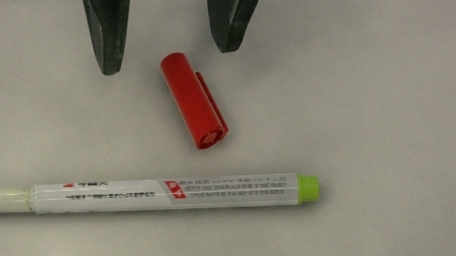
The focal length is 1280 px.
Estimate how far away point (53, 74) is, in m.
0.491
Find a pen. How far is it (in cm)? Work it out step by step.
Pixel: (199, 186)
Edges: (125, 181), (126, 210)
Apparent span = sqrt((126 - 125)**2 + (210 - 181)**2) = 29 px
Actual span ~ 1.0 cm
Depth = focal length * actual span / apparent span = 1280 * 1.0 / 29 = 44.1 cm
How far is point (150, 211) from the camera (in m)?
0.454
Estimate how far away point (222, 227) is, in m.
0.451
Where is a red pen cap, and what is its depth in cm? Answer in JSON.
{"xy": [195, 107], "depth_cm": 46.8}
